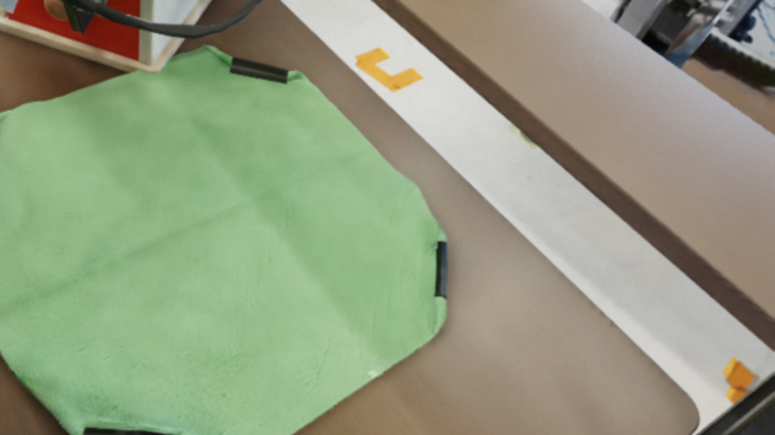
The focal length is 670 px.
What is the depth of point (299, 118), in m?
0.540
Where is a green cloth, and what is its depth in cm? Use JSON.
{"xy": [225, 291], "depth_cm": 41.8}
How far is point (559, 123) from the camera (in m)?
0.395
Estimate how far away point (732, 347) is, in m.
1.362
